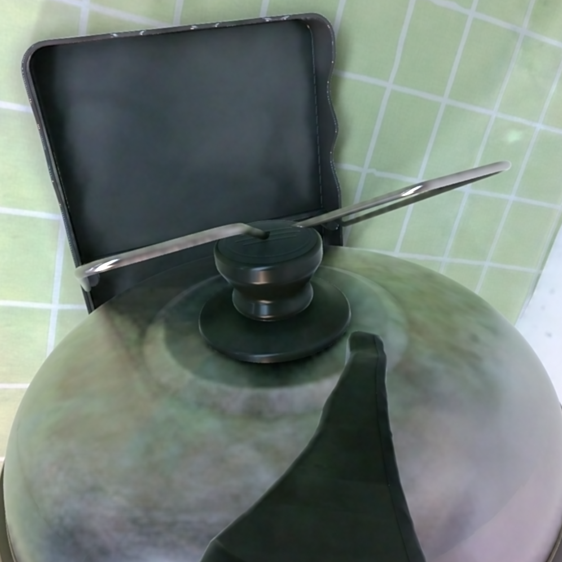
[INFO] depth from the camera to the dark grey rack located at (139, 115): 26.3 cm
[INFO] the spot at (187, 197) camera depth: 28.7 cm
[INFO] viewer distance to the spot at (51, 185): 26.3 cm
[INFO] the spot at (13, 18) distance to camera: 23.3 cm
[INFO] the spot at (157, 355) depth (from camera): 19.0 cm
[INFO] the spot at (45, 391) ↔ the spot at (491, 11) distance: 29.9 cm
